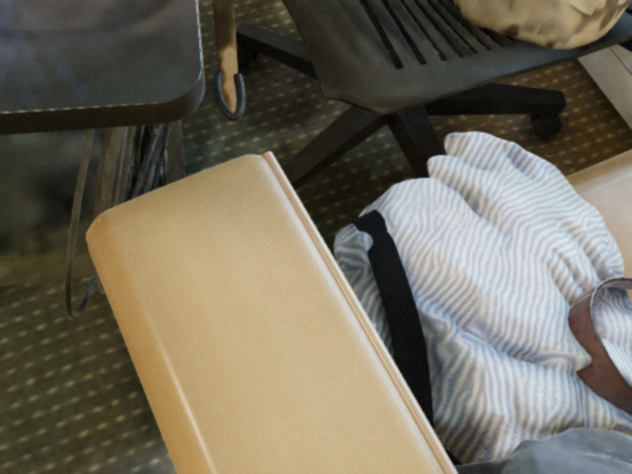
Measured from the camera, the farther of the black chair at x=331, y=58 and the brown belt at x=603, y=373 is the black chair.
Measured from the camera, the farther of point x=42, y=433 and point x=485, y=161 is point x=42, y=433.
Measured from the camera, the farther of point x=528, y=41 and point x=80, y=337 is point x=80, y=337.
Measured from the camera, the farther of point x=491, y=175 and point x=304, y=120 is point x=304, y=120.
The range from the camera to point x=313, y=451 is 25.8 cm.
The 3D distance between point x=528, y=41 and point x=304, y=120 comes to 50.9 cm.
